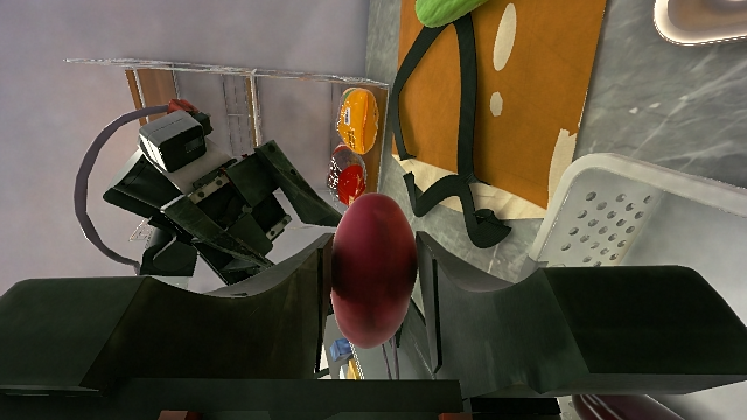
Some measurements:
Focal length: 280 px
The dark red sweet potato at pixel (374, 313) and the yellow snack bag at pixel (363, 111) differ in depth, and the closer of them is the dark red sweet potato.
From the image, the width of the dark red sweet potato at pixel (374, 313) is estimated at 4.2 cm.
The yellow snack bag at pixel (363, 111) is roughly 8.4 cm across.
